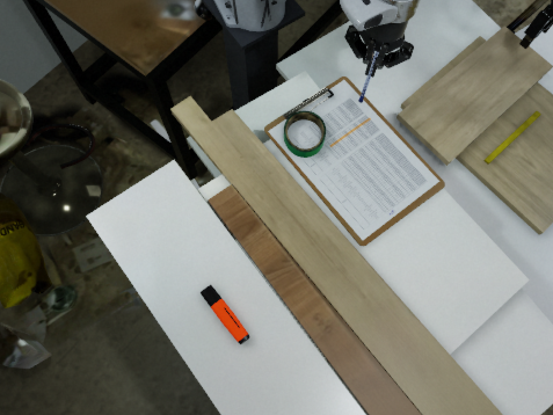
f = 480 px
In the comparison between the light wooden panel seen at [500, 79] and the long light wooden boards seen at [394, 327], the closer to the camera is the long light wooden boards.
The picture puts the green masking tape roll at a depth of 38.7 inches.
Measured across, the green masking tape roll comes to 3.3 inches.
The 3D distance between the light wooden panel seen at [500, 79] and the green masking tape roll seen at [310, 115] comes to 21.5 inches.
